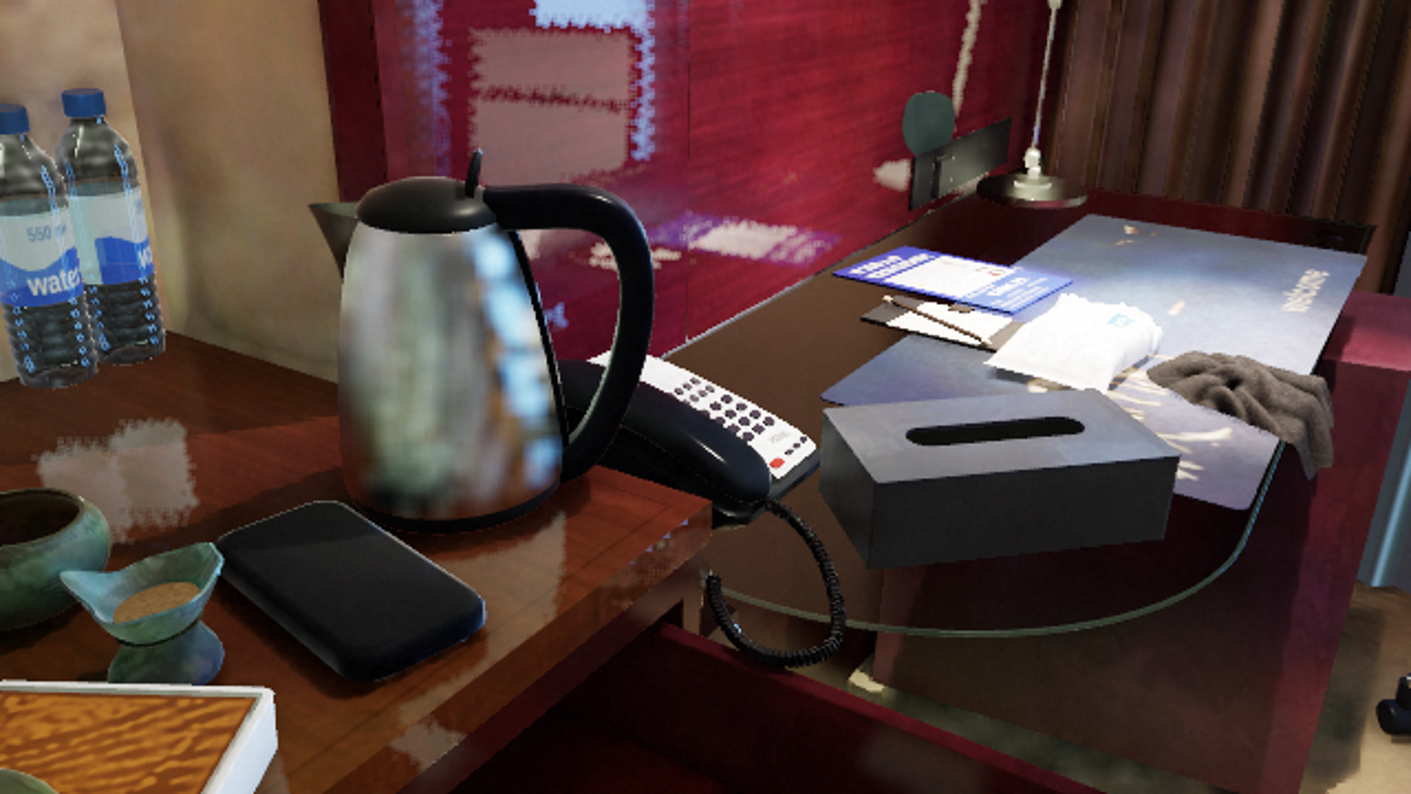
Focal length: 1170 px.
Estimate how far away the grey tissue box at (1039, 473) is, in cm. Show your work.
True size ≈ 27.8 cm
Opposite edges: (817, 491), (1179, 463)
Size in the image = √((1179 - 817)² + (491 - 463)²) = 363 px
Distance = focal length × true size / size in the image = 1170 × 27.8 / 363 = 89.6 cm
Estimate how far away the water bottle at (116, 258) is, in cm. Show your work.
True size ≈ 20.8 cm
Opposite edges: (86, 116), (138, 363)
Size in the image = √((138 - 86)² + (363 - 116)²) = 252 px
Distance = focal length × true size / size in the image = 1170 × 20.8 / 252 = 96.6 cm
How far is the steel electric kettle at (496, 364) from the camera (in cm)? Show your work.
True size ≈ 23.1 cm
Opposite edges: (471, 161), (516, 520)
Size in the image = √((516 - 471)² + (520 - 161)²) = 362 px
Distance = focal length × true size / size in the image = 1170 × 23.1 / 362 = 74.7 cm
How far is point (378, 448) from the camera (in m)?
0.737
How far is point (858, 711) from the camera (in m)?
0.724
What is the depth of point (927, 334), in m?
1.319
